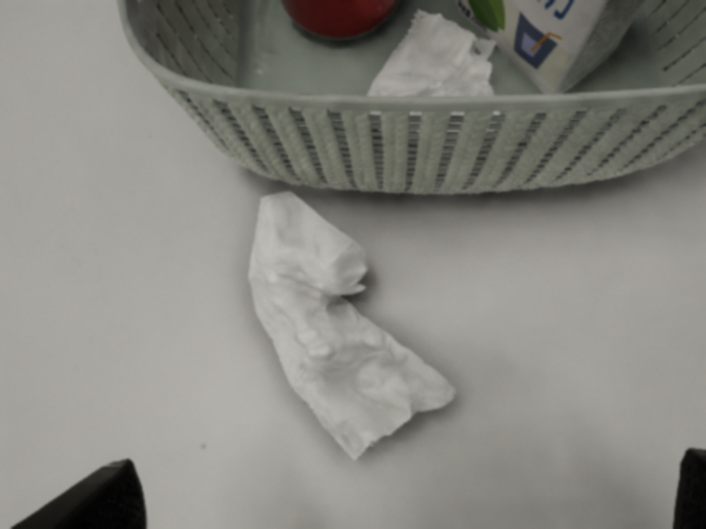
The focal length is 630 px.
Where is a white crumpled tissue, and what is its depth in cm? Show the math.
Location: (288, 256)
Opposite edges: (259, 212), (398, 427)
Apparent span = sqrt((398 - 259)**2 + (427 - 212)**2) = 256 px
Actual span ~ 9.3 cm
Distance = focal length * actual span / apparent span = 630 * 9.3 / 256 = 22.9 cm
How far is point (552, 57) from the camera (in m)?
0.248
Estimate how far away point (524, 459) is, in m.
0.232
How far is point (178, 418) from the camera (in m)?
0.241
